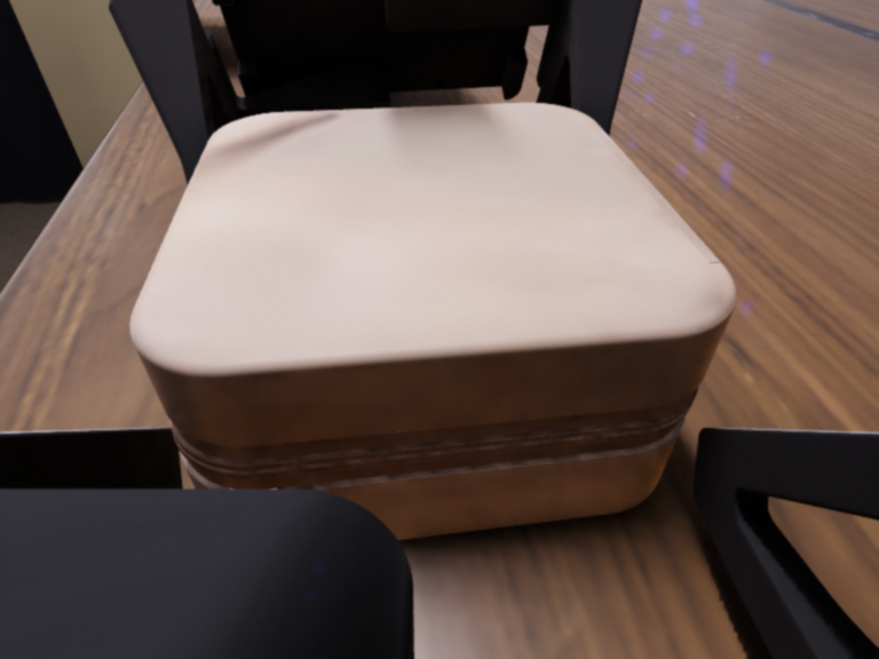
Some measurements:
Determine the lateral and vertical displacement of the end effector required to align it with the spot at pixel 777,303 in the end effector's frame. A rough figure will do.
Right: 10 centimetres, up: 2 centimetres
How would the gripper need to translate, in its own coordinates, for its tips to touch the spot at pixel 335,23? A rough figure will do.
Left: 3 centimetres, up: 11 centimetres, forward: 11 centimetres
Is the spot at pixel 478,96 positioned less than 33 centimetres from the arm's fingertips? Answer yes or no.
Yes
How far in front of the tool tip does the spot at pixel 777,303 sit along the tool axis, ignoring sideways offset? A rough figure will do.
Approximately 6 centimetres
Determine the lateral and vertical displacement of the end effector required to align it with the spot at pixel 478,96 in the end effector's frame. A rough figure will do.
Right: 2 centimetres, up: 10 centimetres
